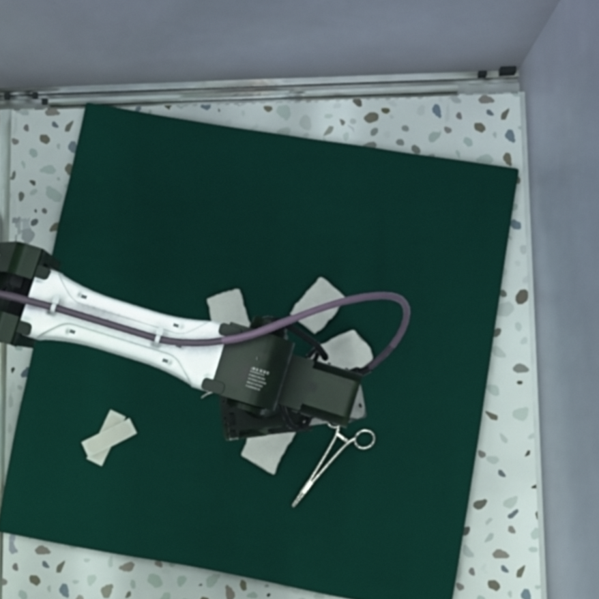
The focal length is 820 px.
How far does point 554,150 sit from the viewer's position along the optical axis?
1011 mm

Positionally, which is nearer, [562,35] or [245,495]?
[562,35]

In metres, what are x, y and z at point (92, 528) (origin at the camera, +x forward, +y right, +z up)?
(1.065, -0.275, -0.304)

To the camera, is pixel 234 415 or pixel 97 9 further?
pixel 97 9

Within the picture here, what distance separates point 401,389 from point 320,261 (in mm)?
201

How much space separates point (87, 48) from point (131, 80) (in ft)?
0.367

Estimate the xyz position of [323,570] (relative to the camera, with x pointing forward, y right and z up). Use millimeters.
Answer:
(1053, 31, -351)

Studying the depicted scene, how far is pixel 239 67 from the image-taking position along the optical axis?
1.146 m

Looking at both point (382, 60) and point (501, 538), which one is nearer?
point (501, 538)

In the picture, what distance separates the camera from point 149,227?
1117 mm

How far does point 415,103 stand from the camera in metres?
1.137

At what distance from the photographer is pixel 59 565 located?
1.064 metres

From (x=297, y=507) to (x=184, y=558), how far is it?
0.162 metres

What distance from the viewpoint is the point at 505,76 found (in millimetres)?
1174

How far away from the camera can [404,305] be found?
0.825 meters

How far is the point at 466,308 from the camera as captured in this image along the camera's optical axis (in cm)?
109.4

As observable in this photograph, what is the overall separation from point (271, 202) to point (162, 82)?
0.253 metres
